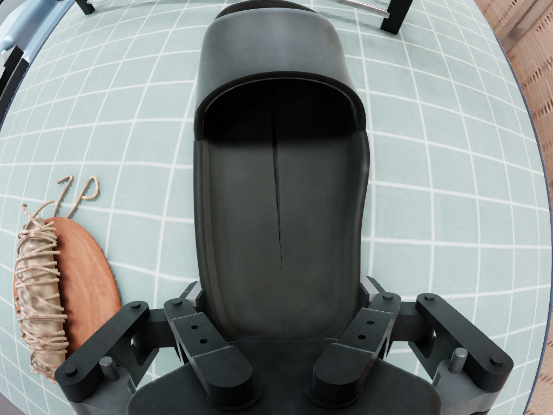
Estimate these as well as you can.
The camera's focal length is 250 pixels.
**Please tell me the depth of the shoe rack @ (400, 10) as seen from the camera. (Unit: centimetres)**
16.5 centimeters

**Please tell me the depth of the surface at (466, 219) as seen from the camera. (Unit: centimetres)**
15.8 centimeters

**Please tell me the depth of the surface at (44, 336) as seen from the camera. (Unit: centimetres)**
11.5 centimeters

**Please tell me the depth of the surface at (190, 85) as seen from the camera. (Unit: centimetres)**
18.6 centimeters

